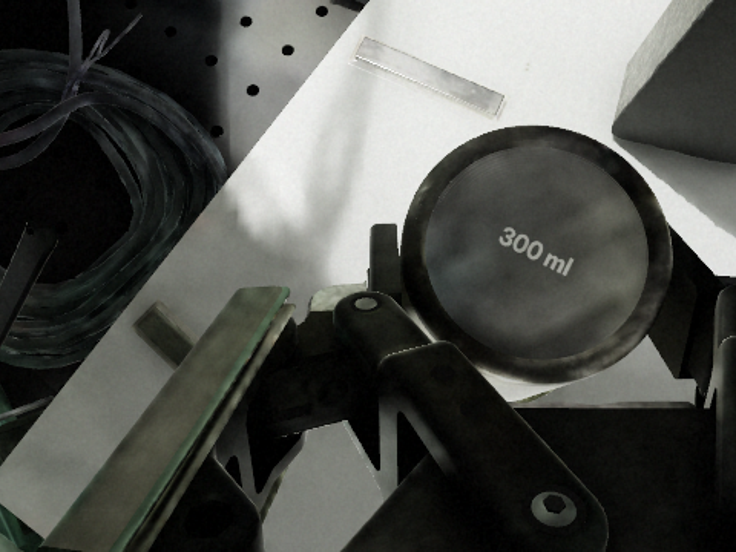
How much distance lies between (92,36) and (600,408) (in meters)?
0.310

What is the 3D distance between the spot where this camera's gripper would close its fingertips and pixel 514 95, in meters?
0.108

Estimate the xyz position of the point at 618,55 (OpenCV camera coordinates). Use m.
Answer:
(0.096, -0.084, 0.264)

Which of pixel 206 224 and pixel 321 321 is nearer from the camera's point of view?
pixel 321 321

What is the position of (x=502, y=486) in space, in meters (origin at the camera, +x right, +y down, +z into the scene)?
(0.015, 0.024, 0.080)

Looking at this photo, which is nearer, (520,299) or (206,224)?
(520,299)

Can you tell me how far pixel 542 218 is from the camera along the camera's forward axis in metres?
0.146

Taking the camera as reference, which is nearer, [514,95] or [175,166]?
[514,95]

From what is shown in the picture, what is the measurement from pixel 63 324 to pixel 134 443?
0.210 meters

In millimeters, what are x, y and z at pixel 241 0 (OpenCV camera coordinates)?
(-60, -130, 330)

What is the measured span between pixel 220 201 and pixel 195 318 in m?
0.043

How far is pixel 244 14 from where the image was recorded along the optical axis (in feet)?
1.076

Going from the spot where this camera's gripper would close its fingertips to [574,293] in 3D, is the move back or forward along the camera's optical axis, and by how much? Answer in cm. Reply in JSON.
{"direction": "back", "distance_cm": 3.1}

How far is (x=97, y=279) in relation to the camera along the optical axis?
282 mm

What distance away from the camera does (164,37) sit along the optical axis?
32.7 cm

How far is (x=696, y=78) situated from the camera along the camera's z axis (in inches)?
8.22

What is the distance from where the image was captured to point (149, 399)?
0.238 meters

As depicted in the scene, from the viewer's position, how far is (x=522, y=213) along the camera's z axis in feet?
0.481

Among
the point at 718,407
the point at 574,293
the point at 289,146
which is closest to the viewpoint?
the point at 718,407

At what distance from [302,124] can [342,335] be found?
0.154m

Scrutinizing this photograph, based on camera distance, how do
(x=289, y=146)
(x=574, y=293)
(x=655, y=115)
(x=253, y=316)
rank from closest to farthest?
(x=253, y=316)
(x=574, y=293)
(x=655, y=115)
(x=289, y=146)

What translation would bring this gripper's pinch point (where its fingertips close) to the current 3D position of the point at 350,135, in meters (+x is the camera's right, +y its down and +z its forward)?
(-0.042, -0.045, 0.085)

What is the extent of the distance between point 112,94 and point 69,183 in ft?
0.164

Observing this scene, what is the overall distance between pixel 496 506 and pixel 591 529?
0.034 feet

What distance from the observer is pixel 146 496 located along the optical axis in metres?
0.081

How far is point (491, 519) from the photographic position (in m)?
0.078

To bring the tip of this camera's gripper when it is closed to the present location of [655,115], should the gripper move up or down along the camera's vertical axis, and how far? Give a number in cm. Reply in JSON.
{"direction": "up", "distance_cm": 4.7}
